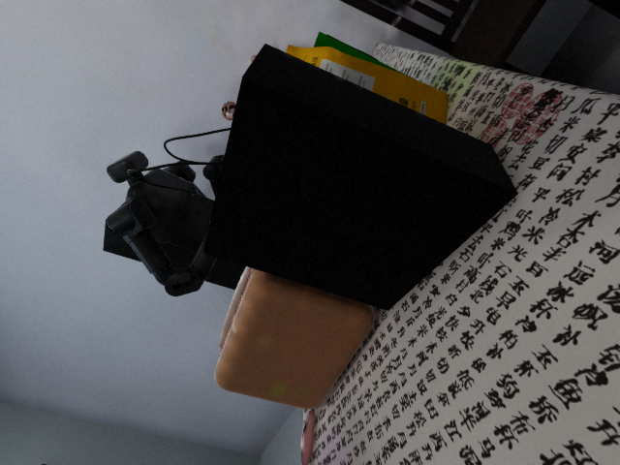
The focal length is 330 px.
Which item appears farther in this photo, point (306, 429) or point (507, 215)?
point (306, 429)

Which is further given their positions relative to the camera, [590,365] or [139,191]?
[139,191]

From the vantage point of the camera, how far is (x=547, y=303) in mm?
279

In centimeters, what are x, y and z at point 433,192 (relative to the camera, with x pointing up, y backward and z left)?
(4.5, -36.2, -13.8)

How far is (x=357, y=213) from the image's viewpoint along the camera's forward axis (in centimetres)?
39.6

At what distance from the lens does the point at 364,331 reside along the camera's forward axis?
1.824 feet

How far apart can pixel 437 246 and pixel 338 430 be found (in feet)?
1.222

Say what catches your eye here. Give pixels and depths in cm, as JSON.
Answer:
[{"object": "black paper bag", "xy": [373, 210], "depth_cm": 39.0}]

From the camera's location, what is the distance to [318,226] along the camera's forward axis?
0.418 metres

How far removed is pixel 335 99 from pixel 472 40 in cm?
120.9

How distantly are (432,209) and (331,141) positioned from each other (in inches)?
5.74

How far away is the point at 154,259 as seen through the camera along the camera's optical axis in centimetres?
118.7

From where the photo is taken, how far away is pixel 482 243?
1.242ft

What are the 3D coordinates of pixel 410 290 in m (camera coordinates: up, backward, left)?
(-0.087, -0.492, -0.152)

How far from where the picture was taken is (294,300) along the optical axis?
1.711ft

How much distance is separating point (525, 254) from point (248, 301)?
1.269 feet

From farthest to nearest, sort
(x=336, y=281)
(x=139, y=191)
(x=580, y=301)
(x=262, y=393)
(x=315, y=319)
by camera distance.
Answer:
1. (x=139, y=191)
2. (x=262, y=393)
3. (x=315, y=319)
4. (x=336, y=281)
5. (x=580, y=301)

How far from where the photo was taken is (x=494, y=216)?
14.77 inches
